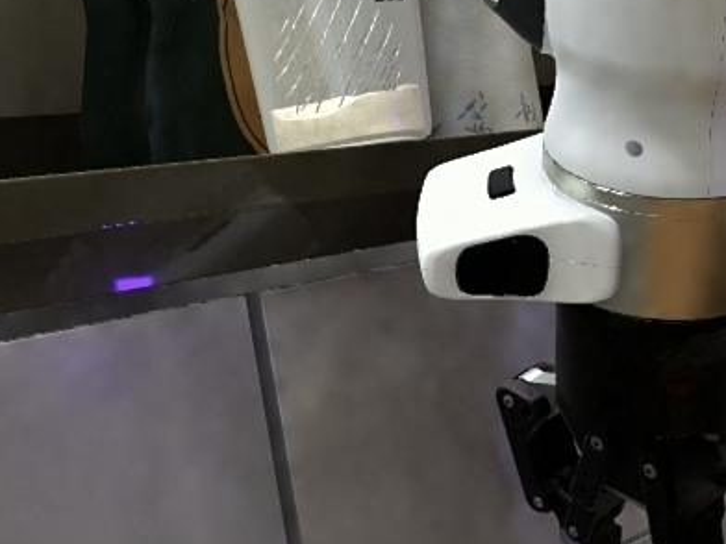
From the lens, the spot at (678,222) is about 46 centimeters away.
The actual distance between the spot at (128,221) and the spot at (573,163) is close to 15 centimeters.
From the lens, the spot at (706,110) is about 44 centimeters away.
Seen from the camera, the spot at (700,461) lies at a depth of 53 centimeters.
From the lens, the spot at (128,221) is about 48 centimeters away.
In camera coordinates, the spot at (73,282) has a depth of 46 centimeters.
